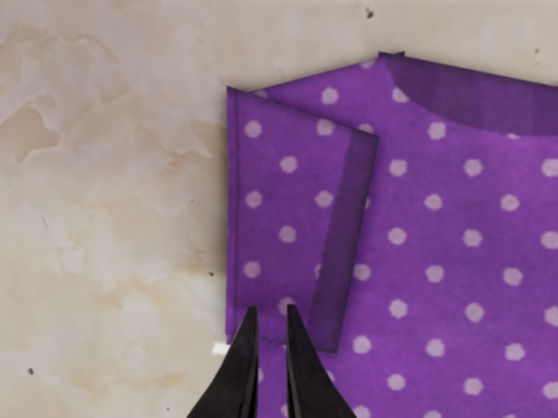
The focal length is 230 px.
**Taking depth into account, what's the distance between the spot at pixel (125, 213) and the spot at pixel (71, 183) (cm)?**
3.7

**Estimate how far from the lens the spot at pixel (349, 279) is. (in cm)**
11.2

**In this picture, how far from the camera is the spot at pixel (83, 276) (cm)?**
13.7

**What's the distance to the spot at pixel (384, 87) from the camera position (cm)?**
11.4

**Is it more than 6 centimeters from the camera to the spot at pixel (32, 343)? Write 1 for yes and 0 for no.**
1

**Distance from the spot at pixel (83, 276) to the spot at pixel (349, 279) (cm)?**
15.4

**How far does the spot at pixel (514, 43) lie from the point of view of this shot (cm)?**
11.3

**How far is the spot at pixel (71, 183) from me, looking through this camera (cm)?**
13.4

